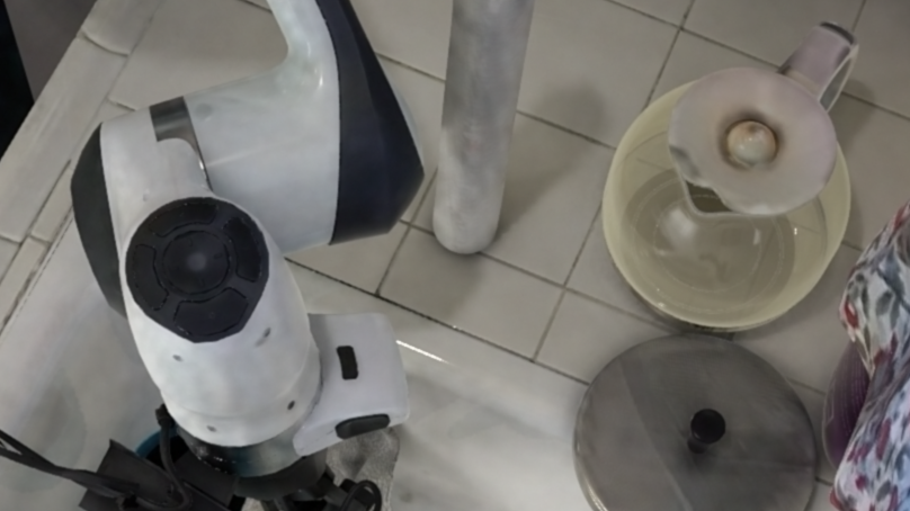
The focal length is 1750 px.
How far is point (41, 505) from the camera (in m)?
1.182
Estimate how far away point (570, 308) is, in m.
1.154
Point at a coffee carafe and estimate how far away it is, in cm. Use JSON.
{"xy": [748, 176], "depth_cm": 104.2}
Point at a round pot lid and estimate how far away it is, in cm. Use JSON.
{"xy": [650, 449], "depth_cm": 109.6}
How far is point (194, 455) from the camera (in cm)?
98.6
